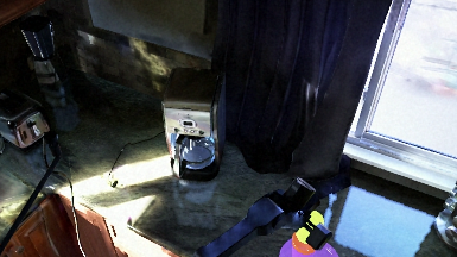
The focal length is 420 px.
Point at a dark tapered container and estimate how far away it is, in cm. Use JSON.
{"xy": [42, 44], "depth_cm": 192.3}
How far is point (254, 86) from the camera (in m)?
1.531
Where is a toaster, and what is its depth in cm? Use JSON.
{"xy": [17, 124], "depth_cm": 163.4}
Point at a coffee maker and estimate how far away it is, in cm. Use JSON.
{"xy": [202, 93], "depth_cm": 139.0}
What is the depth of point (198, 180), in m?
1.565
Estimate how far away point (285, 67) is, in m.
1.358
